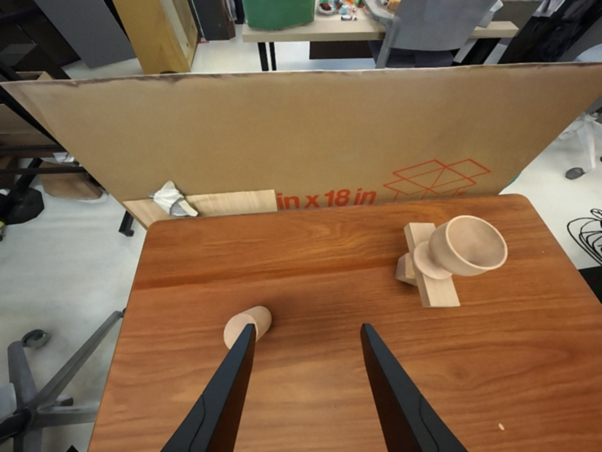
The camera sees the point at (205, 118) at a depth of 21cm.
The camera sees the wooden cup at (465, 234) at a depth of 18cm.
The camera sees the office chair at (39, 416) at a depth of 63cm.
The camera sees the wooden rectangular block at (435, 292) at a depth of 19cm.
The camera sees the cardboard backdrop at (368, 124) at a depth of 23cm.
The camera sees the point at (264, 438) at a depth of 19cm.
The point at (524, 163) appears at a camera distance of 29cm.
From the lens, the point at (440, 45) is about 92cm away.
